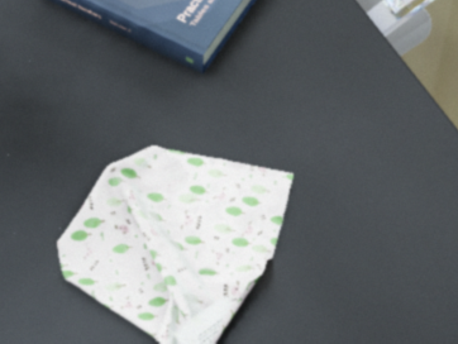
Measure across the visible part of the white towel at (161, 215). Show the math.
Real size ~ 22.7 cm
Edge pixels: (101, 175), (257, 278)
Apparent size = sqrt((257 - 101)**2 + (278 - 175)**2) = 187 px
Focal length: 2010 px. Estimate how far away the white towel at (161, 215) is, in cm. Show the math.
Depth = focal length * real size / apparent size = 2010 * 22.7 / 187 = 244.0 cm
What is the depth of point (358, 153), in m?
2.41
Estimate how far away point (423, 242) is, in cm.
234.6
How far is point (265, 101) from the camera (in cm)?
244.8
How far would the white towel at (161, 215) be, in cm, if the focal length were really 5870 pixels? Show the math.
Depth = focal length * real size / apparent size = 5870 * 22.7 / 187 = 712.6 cm
